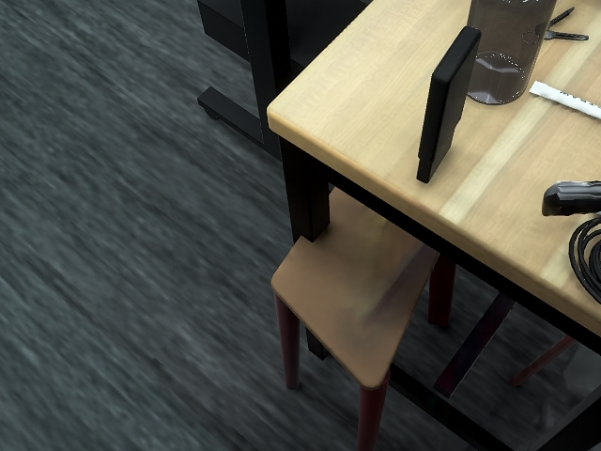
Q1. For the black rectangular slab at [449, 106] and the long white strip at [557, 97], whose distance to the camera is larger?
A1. the long white strip

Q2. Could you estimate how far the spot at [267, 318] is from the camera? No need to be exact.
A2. approx. 1.8 m

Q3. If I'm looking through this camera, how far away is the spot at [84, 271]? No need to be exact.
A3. approx. 1.9 m

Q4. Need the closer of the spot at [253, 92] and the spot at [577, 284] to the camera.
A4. the spot at [577, 284]

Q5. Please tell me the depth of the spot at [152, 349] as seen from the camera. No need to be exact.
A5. approx. 1.8 m

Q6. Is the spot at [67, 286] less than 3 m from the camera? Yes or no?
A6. yes

